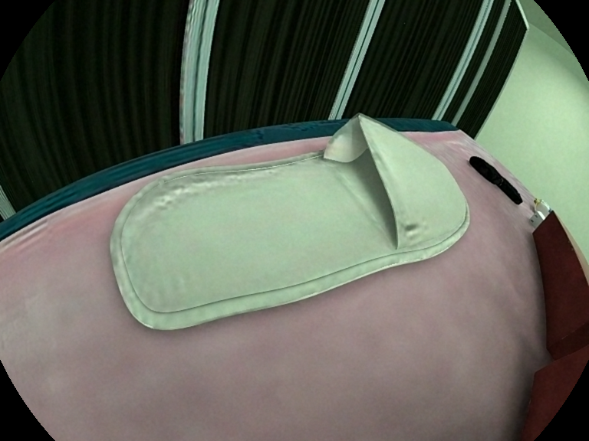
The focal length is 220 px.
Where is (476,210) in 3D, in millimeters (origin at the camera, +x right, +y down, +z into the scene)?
(191, -11, 181)

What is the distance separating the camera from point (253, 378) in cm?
5.7

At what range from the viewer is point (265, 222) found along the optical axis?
3.80 inches

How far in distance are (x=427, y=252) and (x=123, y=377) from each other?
0.145 meters

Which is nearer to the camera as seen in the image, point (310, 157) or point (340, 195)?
point (340, 195)

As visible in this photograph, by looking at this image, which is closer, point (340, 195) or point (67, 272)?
point (67, 272)

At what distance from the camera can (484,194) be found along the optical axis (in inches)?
8.92

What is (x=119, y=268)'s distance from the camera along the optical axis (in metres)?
0.062

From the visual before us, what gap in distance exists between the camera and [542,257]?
0.510 feet

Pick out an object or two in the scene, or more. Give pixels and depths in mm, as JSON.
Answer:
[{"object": "slipper", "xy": [179, 280], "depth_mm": 69}]

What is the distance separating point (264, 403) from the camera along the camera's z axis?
0.052 metres

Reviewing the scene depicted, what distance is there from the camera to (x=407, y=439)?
4.6 centimetres

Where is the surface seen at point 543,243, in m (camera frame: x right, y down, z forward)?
(0.337, 0.032, 0.167)

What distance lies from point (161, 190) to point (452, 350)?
159mm

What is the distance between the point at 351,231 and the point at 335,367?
6.2 cm

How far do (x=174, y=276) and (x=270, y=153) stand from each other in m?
0.102

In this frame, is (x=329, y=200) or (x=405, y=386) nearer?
(x=405, y=386)

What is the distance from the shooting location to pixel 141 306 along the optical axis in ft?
0.186
